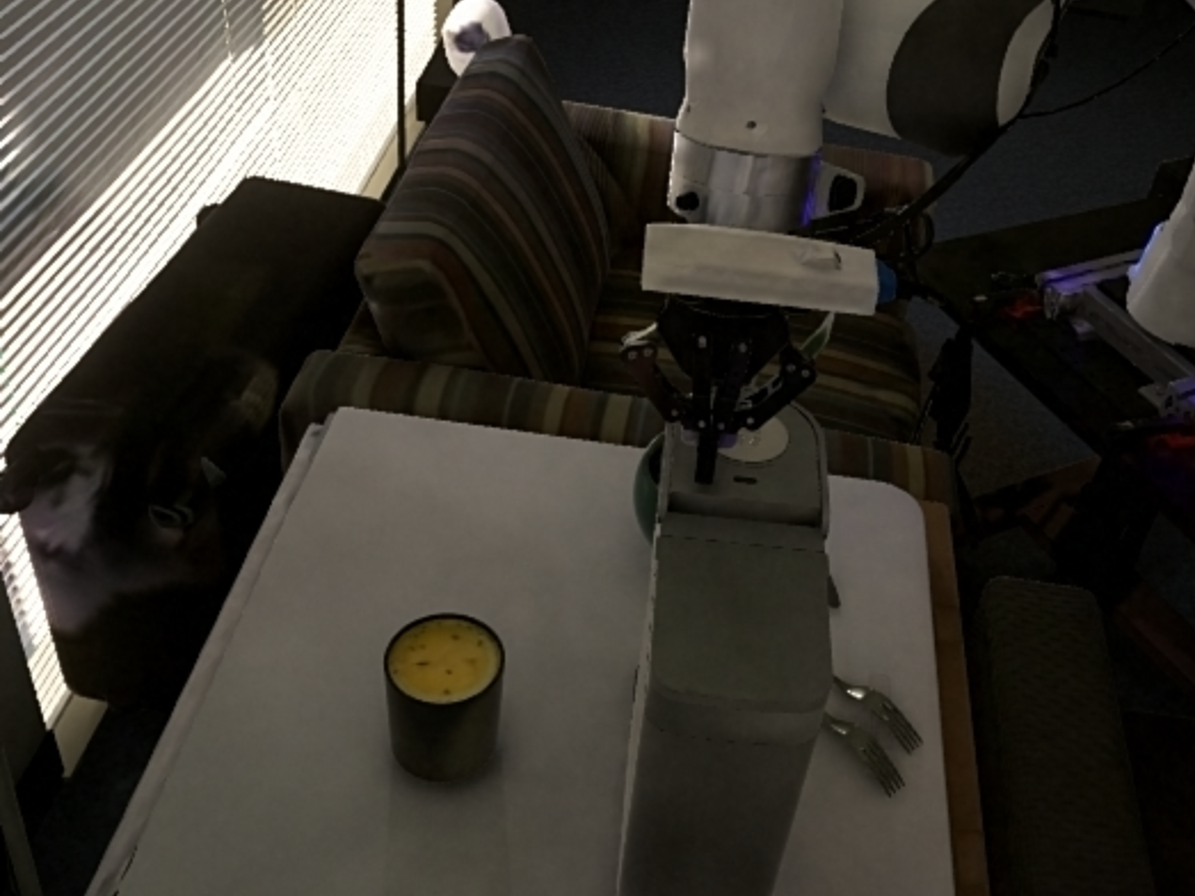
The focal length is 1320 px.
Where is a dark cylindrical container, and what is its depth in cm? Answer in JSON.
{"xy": [464, 680], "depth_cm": 98.3}
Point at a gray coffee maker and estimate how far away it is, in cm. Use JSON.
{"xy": [714, 844], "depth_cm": 84.5}
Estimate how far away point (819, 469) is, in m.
0.906
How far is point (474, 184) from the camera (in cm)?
159.7
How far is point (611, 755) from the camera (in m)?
1.062
